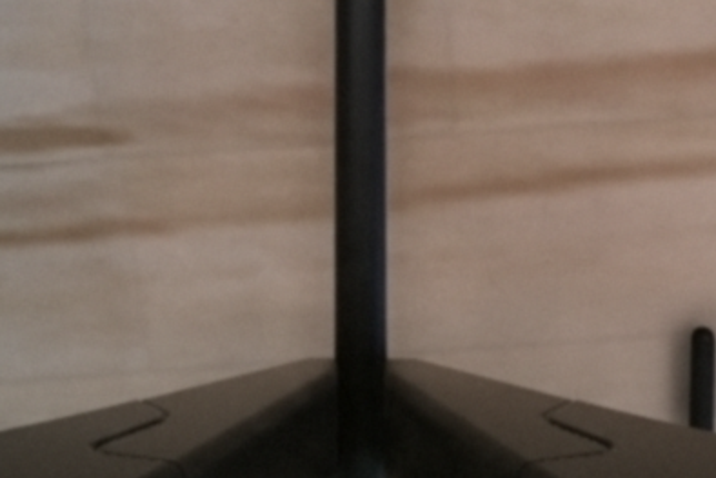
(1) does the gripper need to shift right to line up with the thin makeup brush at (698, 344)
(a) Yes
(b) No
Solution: a
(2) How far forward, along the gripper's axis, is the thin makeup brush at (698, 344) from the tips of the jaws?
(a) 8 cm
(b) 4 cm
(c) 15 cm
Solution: b
